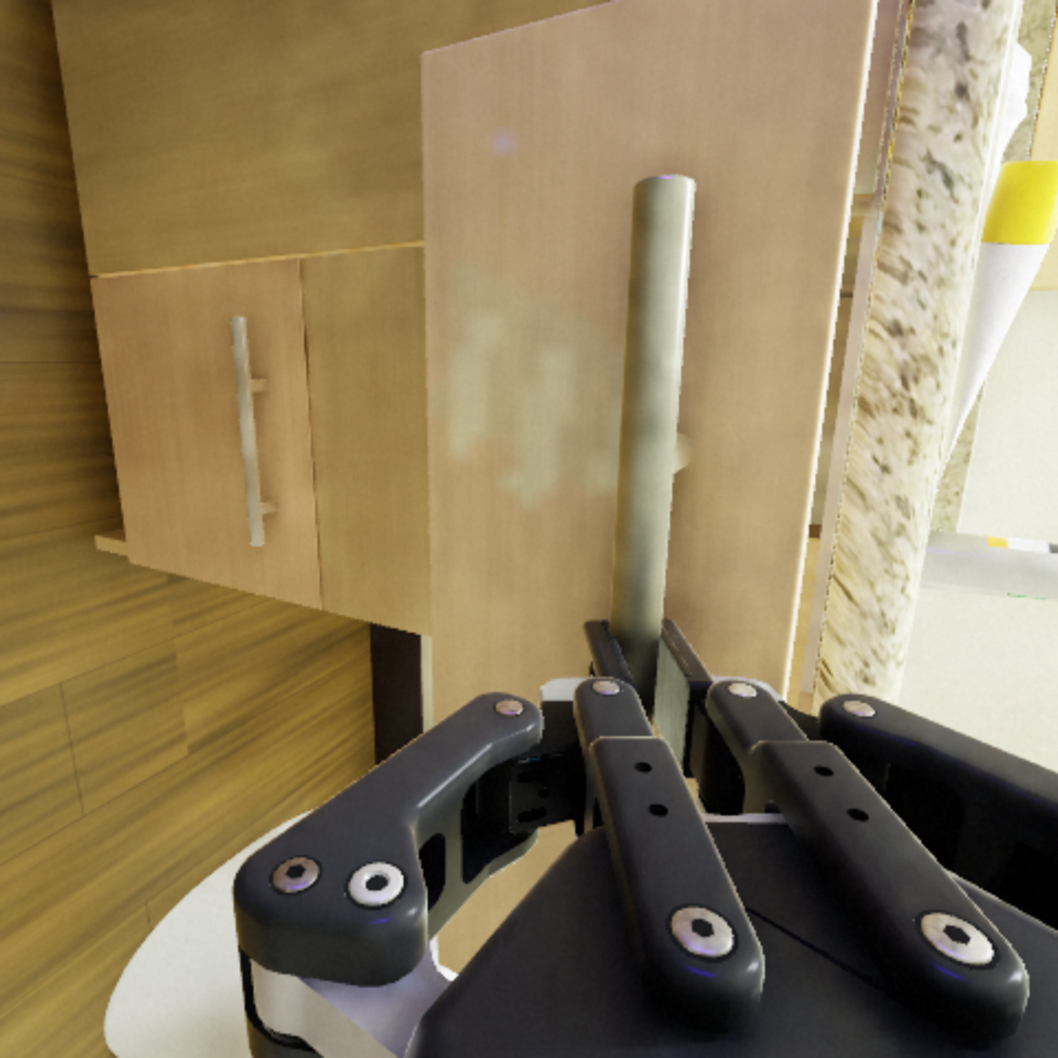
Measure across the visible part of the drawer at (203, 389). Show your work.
Actual size ≈ 30.6 cm
Edges: (196, 269), (216, 583)
Size in pixels = √((216 − 196)² + (583 − 269)²) = 315 px
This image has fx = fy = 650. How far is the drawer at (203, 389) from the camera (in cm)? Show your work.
Depth = focal length × actual size / size in pixels = 650 × 30.6 / 315 = 63.1 cm
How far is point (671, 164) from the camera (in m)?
0.152
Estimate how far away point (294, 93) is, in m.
0.503
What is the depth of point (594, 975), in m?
0.068
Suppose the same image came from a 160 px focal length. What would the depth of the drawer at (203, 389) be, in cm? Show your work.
Depth = focal length × actual size / size in pixels = 160 × 30.6 / 315 = 15.5 cm
